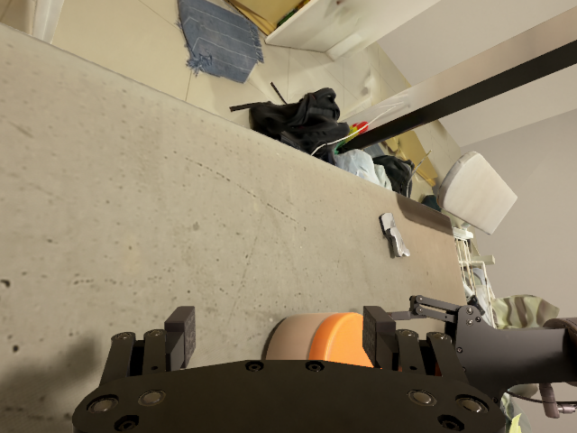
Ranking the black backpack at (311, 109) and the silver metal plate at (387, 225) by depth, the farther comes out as the black backpack.
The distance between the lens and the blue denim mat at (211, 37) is 1552 millimeters.
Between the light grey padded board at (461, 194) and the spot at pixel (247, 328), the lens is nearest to the spot at pixel (247, 328).
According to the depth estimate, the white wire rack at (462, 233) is 770 millimeters from the camera.
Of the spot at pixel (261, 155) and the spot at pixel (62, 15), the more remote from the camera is the spot at pixel (62, 15).
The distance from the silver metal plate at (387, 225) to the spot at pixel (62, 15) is 1252 millimeters.
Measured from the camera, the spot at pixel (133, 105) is 229 millimeters away.
